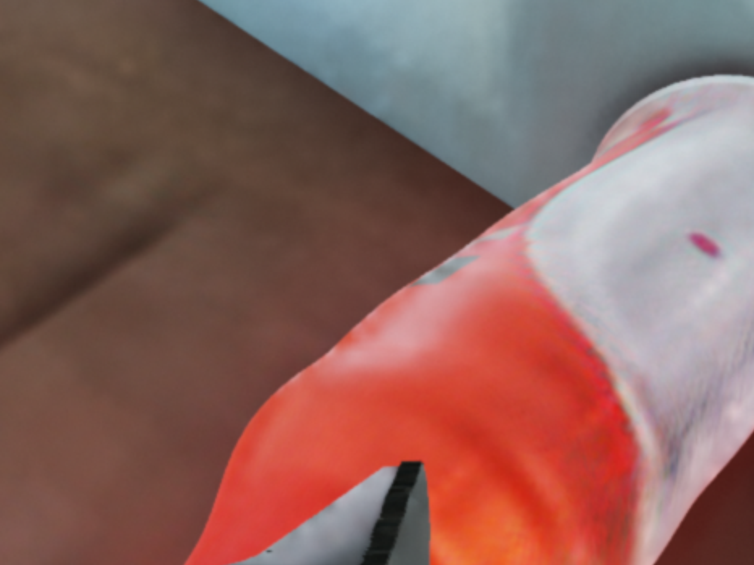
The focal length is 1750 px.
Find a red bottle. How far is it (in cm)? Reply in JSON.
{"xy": [686, 256], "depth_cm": 41.6}
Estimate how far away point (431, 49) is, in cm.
54.1
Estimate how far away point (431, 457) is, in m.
0.343
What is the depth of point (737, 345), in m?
0.419
